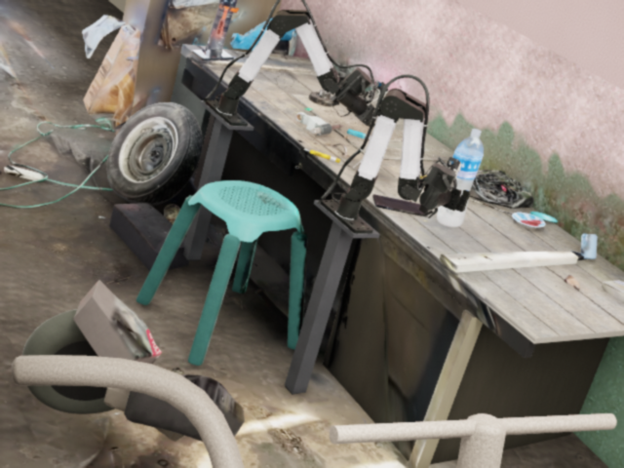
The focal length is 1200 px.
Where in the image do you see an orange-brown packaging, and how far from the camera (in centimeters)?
(107, 97), 503.7 centimeters

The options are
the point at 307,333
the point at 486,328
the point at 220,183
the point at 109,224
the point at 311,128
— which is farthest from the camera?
the point at 109,224

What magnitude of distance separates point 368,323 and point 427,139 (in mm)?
980

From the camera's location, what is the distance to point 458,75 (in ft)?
14.425

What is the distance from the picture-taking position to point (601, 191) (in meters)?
3.834

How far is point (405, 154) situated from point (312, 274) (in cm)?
103.8

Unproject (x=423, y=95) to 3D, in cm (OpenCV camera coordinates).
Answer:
(42.3, -52.6, 455.8)

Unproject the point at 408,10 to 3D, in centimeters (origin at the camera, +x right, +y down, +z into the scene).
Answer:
(36.9, -86.1, 462.9)

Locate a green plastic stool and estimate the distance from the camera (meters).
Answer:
(264, 206), 3.872 meters

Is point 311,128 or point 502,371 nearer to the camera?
point 502,371

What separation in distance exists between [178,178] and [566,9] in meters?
1.560

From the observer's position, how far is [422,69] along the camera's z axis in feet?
14.962

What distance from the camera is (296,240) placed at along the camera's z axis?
3.870 meters

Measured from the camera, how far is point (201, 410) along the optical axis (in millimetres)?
2771

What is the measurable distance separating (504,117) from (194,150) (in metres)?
1.182

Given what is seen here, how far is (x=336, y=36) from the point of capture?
5018 millimetres

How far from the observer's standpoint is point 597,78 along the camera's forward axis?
3852 millimetres

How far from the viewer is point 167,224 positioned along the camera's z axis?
4440 millimetres

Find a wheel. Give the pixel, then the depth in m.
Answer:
[144, 175], 4.682 m

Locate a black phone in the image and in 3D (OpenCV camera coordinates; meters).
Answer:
(408, 207), at (0.299, -0.084, 3.752)

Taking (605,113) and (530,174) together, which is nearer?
(605,113)
